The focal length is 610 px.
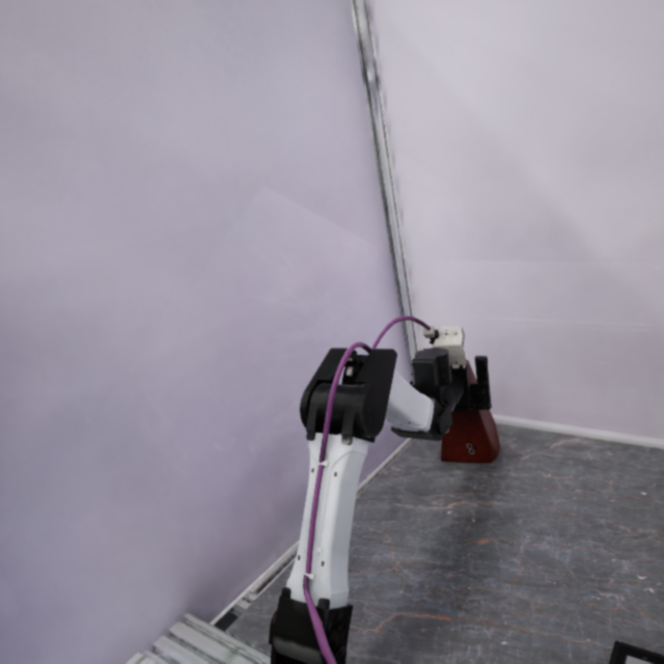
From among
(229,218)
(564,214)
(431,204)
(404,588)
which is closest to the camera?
(404,588)

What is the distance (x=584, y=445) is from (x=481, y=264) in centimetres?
41.4

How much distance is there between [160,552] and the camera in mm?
918

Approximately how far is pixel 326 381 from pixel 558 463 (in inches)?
23.62

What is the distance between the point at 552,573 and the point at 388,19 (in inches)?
40.84

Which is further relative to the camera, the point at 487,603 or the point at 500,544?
the point at 500,544

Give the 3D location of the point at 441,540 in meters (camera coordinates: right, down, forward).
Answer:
(0.182, 0.346, 1.007)

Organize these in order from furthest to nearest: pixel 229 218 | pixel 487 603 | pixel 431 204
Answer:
pixel 431 204 → pixel 229 218 → pixel 487 603

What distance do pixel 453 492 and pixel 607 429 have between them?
364 millimetres

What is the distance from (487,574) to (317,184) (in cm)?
73.2

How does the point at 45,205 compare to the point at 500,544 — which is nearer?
the point at 45,205

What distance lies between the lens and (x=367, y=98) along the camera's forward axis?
1.24 m

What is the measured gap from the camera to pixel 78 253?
2.591 feet

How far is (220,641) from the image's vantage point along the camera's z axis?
0.90m

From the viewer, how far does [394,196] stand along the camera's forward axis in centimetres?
130.6

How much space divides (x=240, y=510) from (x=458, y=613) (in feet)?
1.29

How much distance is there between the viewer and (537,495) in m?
1.07

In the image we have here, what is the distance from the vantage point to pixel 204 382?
3.162ft

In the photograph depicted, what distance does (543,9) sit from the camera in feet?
3.36

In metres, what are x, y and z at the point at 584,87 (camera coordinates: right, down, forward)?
(0.429, -0.415, 1.029)

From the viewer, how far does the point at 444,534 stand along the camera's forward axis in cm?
101.8

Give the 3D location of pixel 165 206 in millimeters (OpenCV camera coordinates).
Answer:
(-244, -183, 887)
